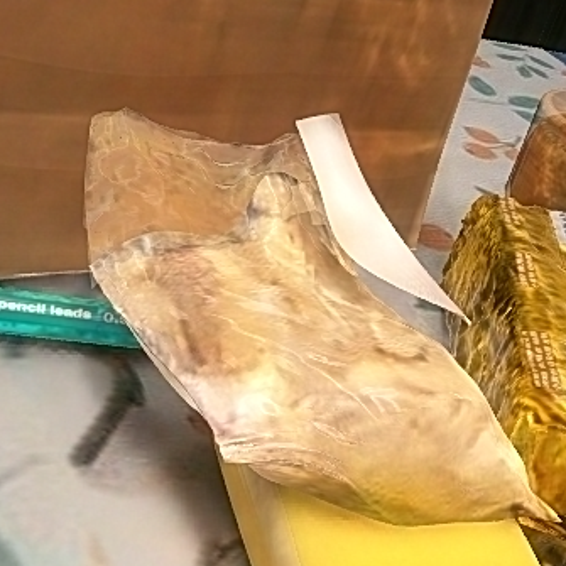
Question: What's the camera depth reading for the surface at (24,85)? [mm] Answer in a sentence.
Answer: The surface at (24,85) sits about 309 mm away.

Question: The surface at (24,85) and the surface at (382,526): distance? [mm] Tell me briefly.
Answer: Just about 170 mm.

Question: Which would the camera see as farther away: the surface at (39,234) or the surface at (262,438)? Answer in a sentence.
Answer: The surface at (39,234) sits farther back.

